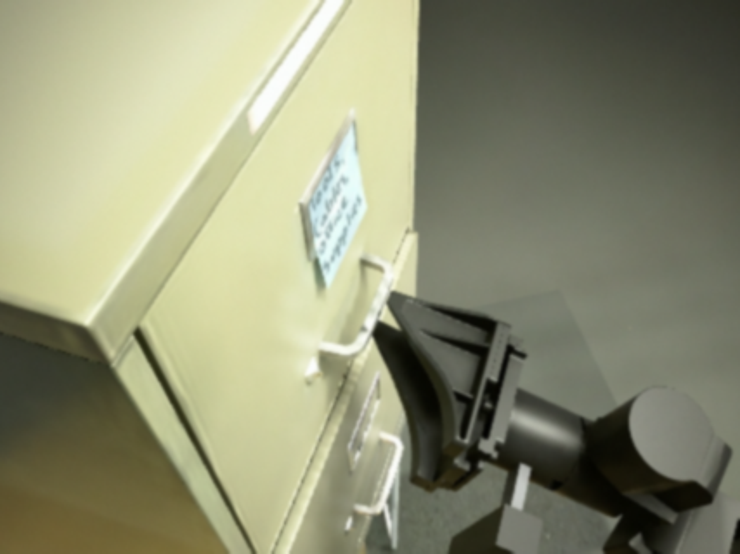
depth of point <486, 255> ~2.38 meters
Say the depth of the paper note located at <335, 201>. ~0.43 meters
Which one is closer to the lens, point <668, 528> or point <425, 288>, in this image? point <668, 528>
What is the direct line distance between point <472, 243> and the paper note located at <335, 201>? ~2.01 meters
